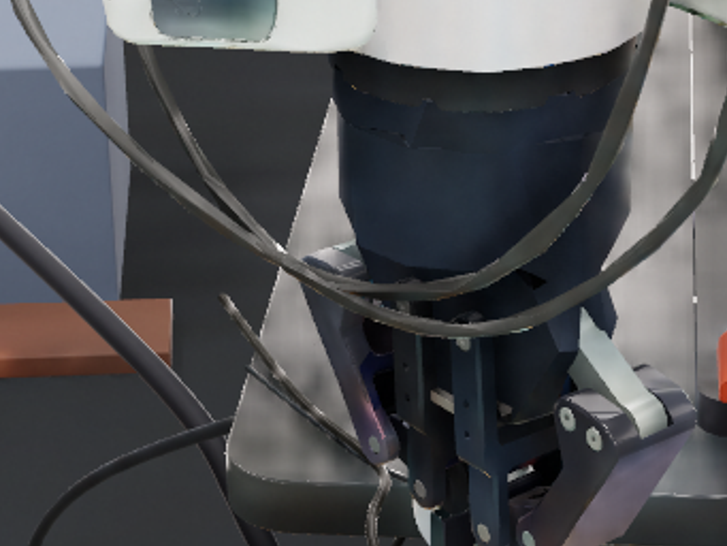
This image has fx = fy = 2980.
Question: Where along the depth axis is the spot at x=276, y=367, counting from the camera, in inches? Digits only.
Answer: 39

Question: How far is the spot at x=593, y=495 to the spot at x=276, y=367, in inches? Digits only.
Answer: 11

Question: quick q: the spot at x=69, y=286 farther from cam than the spot at x=448, y=384?
Answer: Yes

Question: How far off is the spot at x=214, y=466 from whoever took this picture, in inches? Digits only.
Answer: 50

Question: What distance is the spot at x=593, y=495 from the camera at, in inches? Digits only.
Answer: 28

Question: Depth of the spot at x=391, y=82 from the viewer, in inches? Digits only.
Answer: 28

Question: What's the distance between the spot at x=448, y=384 and the spot at x=214, y=466, in inches? Digits only.
Answer: 20

Question: Guess how far the spot at x=672, y=225 is from the lens. Answer in inches. Digits only.
Answer: 27

